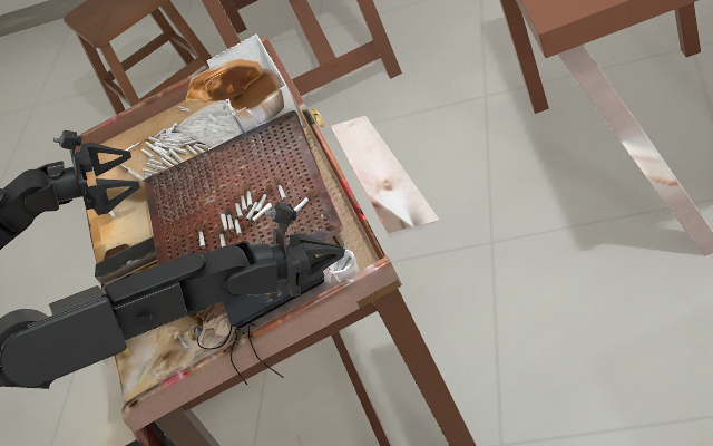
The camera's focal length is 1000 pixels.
Question: Does the black bar @ [121, 264] lie beyond 100cm of the camera? (yes/no)
Answer: Yes

Question: please estimate depth for the reddish-brown perforated plate @ [260, 152]
Give it in cm.
Answer: 189cm

Question: Compute the depth of point [280, 155] in camera coordinates. Give it in cm.
Answer: 186cm

